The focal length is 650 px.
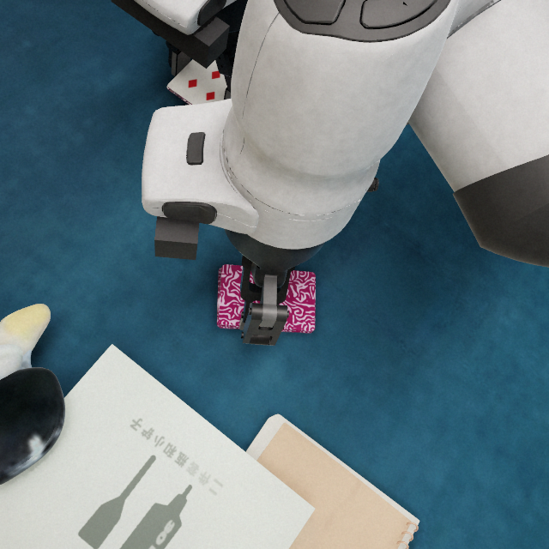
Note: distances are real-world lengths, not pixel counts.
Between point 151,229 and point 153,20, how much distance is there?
7.52 inches

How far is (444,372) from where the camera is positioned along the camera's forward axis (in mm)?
599

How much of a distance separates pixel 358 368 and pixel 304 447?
88 mm

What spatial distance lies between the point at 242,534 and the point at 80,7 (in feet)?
1.76

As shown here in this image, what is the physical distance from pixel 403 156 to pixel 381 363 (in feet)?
0.73

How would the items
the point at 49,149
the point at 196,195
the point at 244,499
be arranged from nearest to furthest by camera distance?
the point at 196,195 < the point at 244,499 < the point at 49,149

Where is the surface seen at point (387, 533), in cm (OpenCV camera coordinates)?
(9.3, 21.4, 53.5)

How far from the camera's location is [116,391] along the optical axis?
48.5 cm

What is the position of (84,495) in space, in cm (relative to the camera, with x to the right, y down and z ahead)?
(-13.4, 15.6, 45.6)

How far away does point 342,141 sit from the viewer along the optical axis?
27.9 centimetres

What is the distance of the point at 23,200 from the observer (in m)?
0.59

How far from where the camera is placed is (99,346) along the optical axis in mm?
553

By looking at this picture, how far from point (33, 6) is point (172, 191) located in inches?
16.59

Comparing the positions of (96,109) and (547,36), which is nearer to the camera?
(547,36)

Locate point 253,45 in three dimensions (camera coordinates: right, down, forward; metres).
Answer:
(-0.009, -0.093, 0.263)

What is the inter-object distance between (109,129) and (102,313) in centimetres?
18.6

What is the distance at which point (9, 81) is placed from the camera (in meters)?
0.62

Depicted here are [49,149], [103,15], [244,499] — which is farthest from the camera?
[103,15]

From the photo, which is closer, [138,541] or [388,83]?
[388,83]

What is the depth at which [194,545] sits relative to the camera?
0.46m

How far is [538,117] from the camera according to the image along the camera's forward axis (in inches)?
10.91

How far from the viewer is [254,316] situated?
0.43 metres

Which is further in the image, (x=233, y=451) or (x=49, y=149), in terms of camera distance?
(x=49, y=149)
